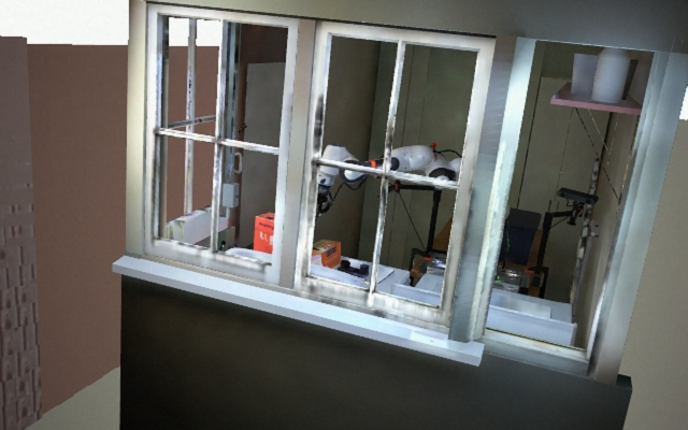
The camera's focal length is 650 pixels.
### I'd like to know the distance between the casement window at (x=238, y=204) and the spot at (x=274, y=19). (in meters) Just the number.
0.66

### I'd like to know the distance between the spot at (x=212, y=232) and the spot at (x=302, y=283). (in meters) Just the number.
0.39

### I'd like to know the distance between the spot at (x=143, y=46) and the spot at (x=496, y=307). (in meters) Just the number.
1.57

